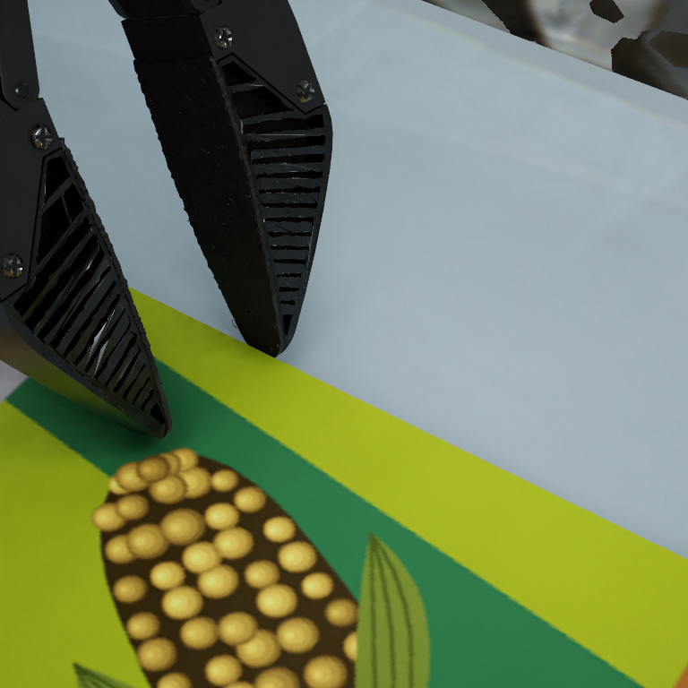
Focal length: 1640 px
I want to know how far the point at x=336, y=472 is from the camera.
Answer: 342 millimeters
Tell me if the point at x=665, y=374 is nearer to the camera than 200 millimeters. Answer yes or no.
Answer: no
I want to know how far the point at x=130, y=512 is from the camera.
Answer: 335 millimeters
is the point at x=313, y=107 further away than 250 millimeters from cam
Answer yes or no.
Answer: yes
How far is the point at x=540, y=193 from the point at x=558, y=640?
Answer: 134 millimeters
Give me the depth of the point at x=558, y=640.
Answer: 313 millimeters
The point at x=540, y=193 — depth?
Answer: 409 millimeters
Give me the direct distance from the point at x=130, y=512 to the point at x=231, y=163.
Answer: 75 millimeters
